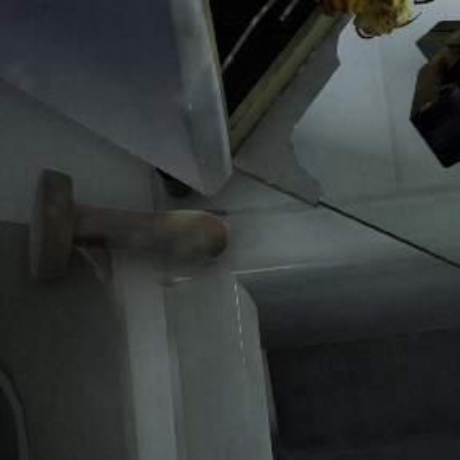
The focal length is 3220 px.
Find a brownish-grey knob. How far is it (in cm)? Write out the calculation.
Location: (61, 226)
Endpoints: (30, 222), (223, 222)
Apparent size = 223 - 30 = 193 px
Physical size: about 8.7 cm
Distance = focal length * physical size / apparent size = 3220 * 8.7 / 193 = 145.2 cm
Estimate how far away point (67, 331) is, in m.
1.448
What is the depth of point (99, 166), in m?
1.498
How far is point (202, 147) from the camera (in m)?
1.414
